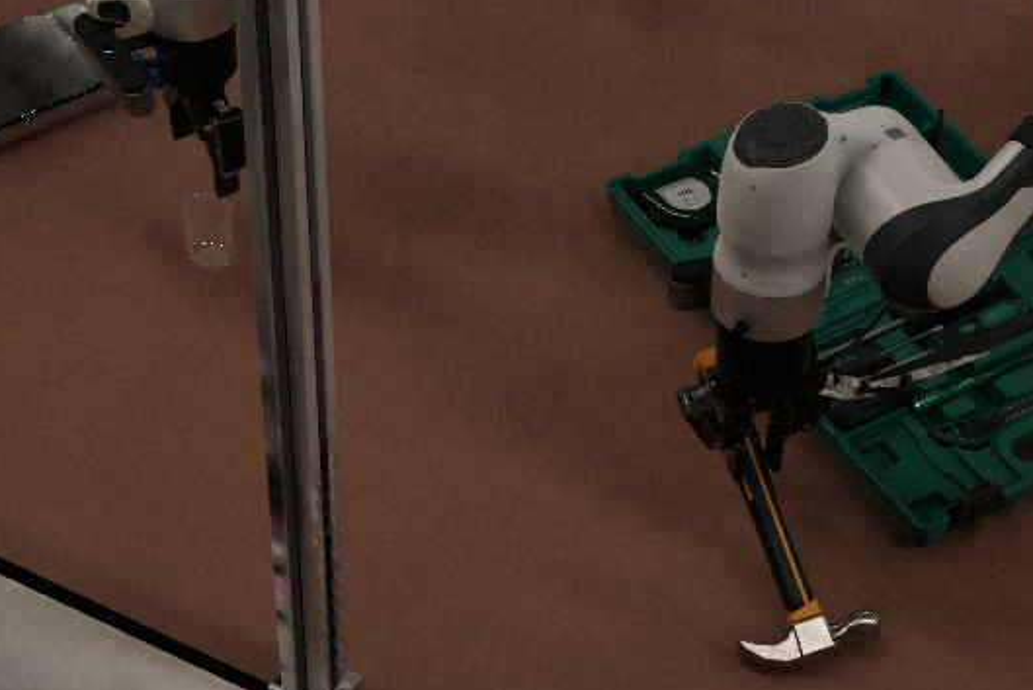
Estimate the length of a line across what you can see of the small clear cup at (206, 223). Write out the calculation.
Real span ≈ 7.4 cm
Endpoints: (203, 271), (209, 191)
Span in the image = √((209 − 203)² + (271 − 191)²) = 80 px
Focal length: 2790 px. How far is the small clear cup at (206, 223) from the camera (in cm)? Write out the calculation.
Distance from the camera = focal length × real span ÷ span in the image = 2790 × 7.4 ÷ 80 = 258.1 cm
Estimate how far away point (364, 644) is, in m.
2.29
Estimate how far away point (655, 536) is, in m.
2.38
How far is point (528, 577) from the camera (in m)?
2.35
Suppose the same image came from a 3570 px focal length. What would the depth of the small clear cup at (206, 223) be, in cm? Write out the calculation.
Distance from the camera = focal length × real span ÷ span in the image = 3570 × 7.4 ÷ 80 = 330.2 cm
